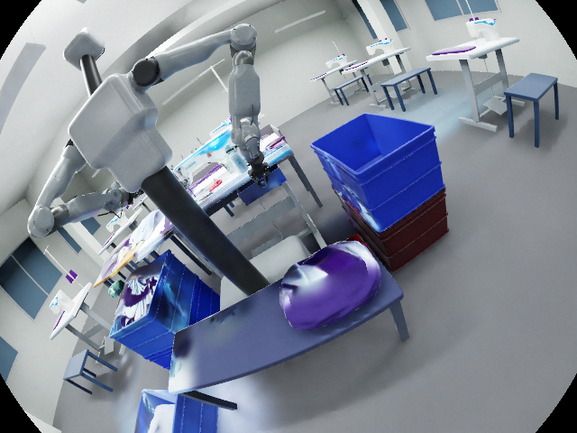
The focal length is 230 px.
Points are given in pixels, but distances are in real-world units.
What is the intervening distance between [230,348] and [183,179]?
0.902 m

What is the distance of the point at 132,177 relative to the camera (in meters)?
0.641

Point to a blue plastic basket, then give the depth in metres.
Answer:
[394,156], 0.727 metres

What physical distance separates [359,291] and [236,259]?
1.745ft

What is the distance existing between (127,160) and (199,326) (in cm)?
74.8

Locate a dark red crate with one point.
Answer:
(421, 229)

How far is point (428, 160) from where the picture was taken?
0.773 m

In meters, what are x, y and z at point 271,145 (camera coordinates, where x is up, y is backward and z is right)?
(0.361, -1.114, -0.085)

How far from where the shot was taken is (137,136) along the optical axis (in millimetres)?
587

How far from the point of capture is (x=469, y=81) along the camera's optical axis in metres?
1.220

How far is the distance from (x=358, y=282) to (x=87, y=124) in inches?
39.40

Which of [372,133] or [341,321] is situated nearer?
[341,321]

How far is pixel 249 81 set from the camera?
0.642 m

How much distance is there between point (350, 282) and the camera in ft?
2.016

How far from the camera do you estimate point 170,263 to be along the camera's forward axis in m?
1.257

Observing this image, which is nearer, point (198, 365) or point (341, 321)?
point (341, 321)

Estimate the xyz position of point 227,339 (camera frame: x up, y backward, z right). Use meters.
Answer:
(-0.468, -0.752, -0.231)

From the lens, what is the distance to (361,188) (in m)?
0.795
